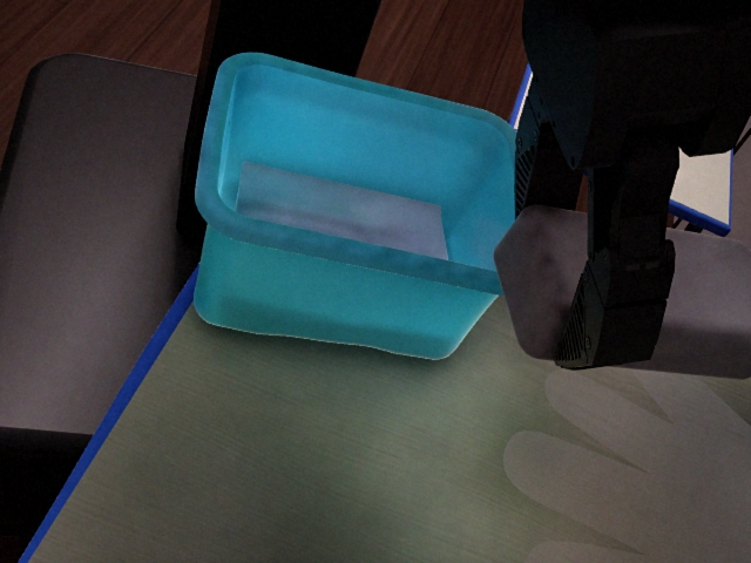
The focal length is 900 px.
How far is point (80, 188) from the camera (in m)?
1.100
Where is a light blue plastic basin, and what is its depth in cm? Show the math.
Pixel: (362, 130)
Edges: (333, 342), (373, 82)
Span in the image = sqrt((373 - 333)^2 + (342 - 82)^2) = 263 px
True span: about 16.2 cm
Depth = focal length * true span / span in the image = 900 * 16.2 / 263 = 55.4 cm
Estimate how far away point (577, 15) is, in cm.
28.3
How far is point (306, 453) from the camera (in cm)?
50.6
